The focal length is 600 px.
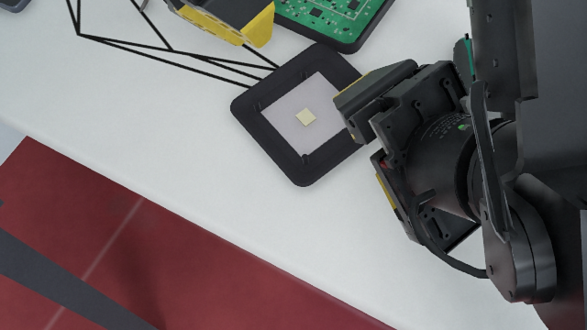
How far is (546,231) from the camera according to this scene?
197 mm

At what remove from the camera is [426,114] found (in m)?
0.348

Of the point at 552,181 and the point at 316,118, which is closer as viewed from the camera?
the point at 552,181

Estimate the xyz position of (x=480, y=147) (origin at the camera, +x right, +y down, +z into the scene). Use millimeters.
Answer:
(71, -7, 226)

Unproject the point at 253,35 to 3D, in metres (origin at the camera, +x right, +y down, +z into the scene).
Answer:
(-0.031, -0.101, 0.464)

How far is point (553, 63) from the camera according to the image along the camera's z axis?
0.744 feet

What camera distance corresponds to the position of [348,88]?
39.8 centimetres

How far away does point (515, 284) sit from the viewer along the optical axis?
7.82 inches

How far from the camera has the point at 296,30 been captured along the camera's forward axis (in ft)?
1.804

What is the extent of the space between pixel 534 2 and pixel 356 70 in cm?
30.2

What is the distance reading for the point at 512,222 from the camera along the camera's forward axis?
203mm

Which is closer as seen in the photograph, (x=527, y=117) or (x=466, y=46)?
(x=527, y=117)

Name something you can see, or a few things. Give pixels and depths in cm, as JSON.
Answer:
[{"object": "black case cover", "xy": [307, 140], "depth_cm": 49.9}]

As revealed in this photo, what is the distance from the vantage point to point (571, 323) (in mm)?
191

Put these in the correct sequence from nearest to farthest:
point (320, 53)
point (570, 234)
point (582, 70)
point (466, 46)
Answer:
point (570, 234) < point (582, 70) < point (466, 46) < point (320, 53)

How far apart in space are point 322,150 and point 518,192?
27.8cm

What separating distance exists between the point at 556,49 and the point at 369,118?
0.145 m

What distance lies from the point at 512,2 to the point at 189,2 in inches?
10.24
